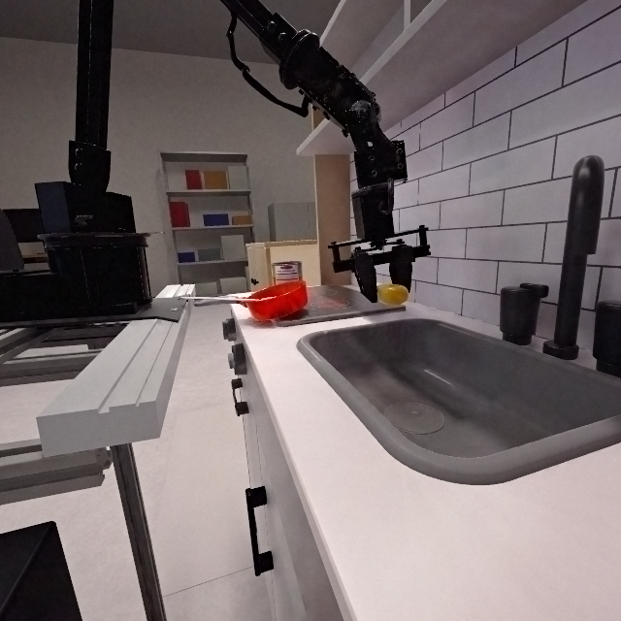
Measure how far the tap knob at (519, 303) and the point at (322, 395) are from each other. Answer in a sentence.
The distance separating the tap knob at (519, 303) and the point at (322, 395) is roughly 7.8 inches.
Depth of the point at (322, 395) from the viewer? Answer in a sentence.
The depth at the point at (322, 395) is 8.7 inches.
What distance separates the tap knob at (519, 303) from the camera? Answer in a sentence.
Seen from the camera, the tap knob at (519, 303) lies at a depth of 11.1 inches.
